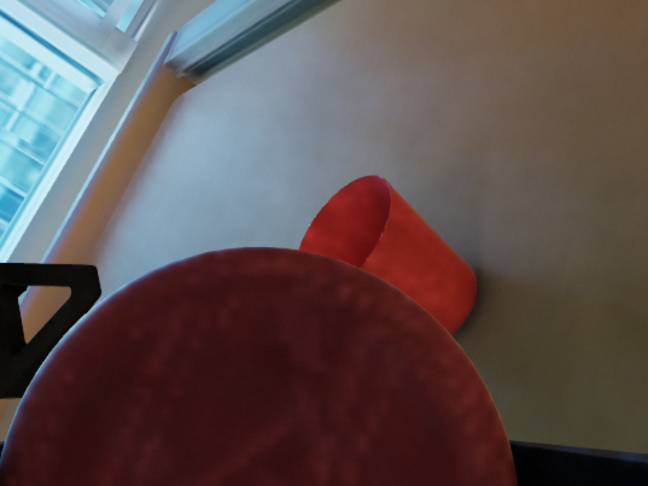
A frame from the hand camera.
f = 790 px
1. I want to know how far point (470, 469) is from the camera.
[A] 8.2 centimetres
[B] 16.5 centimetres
[A] 8.2 centimetres
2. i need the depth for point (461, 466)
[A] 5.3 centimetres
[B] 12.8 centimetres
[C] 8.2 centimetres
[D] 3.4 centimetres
[C] 8.2 centimetres
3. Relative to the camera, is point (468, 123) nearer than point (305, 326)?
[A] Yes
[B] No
[B] No
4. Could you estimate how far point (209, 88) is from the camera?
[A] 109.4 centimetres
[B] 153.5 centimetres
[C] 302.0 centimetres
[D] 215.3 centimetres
[A] 109.4 centimetres
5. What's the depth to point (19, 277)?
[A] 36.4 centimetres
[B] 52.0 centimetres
[A] 36.4 centimetres
